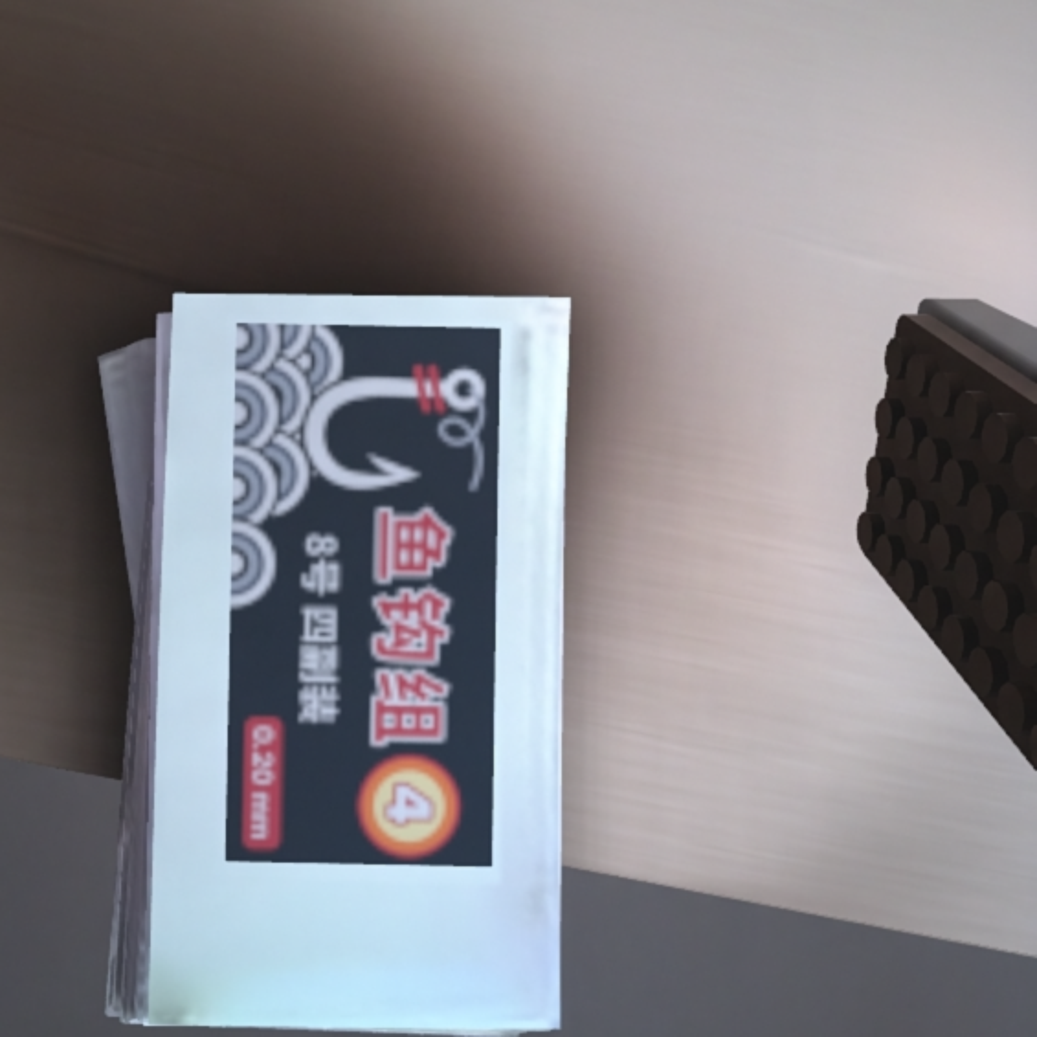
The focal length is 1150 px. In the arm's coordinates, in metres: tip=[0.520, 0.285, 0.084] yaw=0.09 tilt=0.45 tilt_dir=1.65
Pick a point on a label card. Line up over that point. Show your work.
Label card: at (356, 832)
Spot straight below the gripper: (398, 413)
Offset right in the picture: about -0.005 m
Offset up in the picture: about -0.047 m
Picture right, in the arm's axes = (cos(yaw), sin(yaw)) = (cos(0.09), sin(0.09)) = (0.996, 0.090)
Picture up, in the arm's axes = (-sin(yaw), cos(yaw)) = (-0.090, 0.996)
Move = offset right * picture right + offset up * picture up = -0.005 * (0.996, 0.090) + (-0.047) * (-0.090, 0.996) = (-0.001, -0.047) m
New position = tip + move = (0.520, 0.285) + (-0.001, -0.047) = (0.519, 0.238) m
Length of the move = sqrt((-0.001)^2 + (-0.047)^2) = 0.047 m
Lined up to begin with (within 0.02 m)? 0.047 >= 0.02, so no
